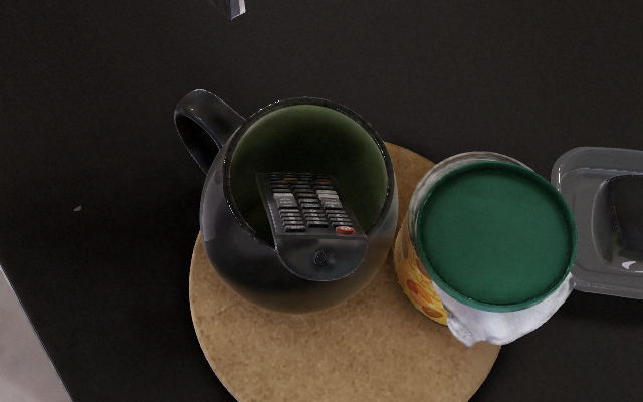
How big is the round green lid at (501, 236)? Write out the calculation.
Physical span ≈ 8.8 cm
Edges: (415, 236), (577, 236)
Span in pixels = 577 − 415 = 162 px
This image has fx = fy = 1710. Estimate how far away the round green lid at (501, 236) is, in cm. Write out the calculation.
Depth = focal length × physical span ÷ span in pixels = 1710 × 8.8 ÷ 162 = 92.9 cm
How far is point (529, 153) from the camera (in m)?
1.020
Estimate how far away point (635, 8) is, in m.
1.061
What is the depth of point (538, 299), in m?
0.895
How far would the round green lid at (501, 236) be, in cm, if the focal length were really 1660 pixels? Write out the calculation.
Depth = focal length × physical span ÷ span in pixels = 1660 × 8.8 ÷ 162 = 90.2 cm
